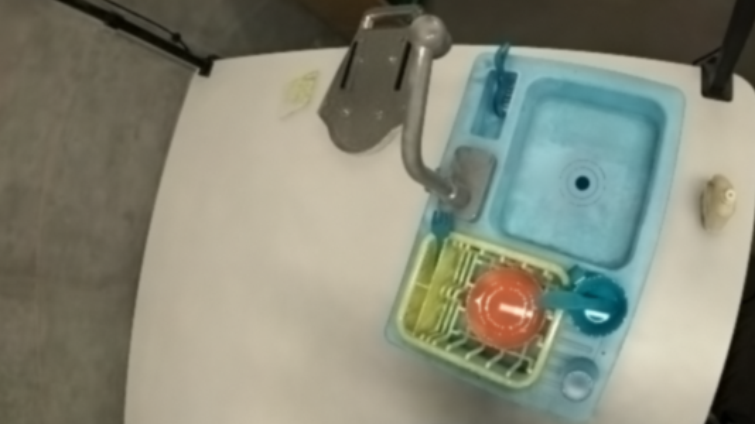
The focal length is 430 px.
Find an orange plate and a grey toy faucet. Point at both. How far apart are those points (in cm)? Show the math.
Orange plate: at (498, 301), depth: about 49.9 cm
Grey toy faucet: at (463, 180), depth: about 47.7 cm
Gap in the image plane: about 15.1 cm
Depth gap = 49.9 - 47.7 = 2.2 cm
Straight-line distance = sqrt(gap in the image plane^2 + depth gap^2) = sqrt(15.1^2 + 2.2^2) = 15.3 cm
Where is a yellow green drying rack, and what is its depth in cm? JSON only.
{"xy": [431, 289], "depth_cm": 48.7}
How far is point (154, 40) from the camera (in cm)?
79.7
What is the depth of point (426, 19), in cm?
32.0
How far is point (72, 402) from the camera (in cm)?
81.7
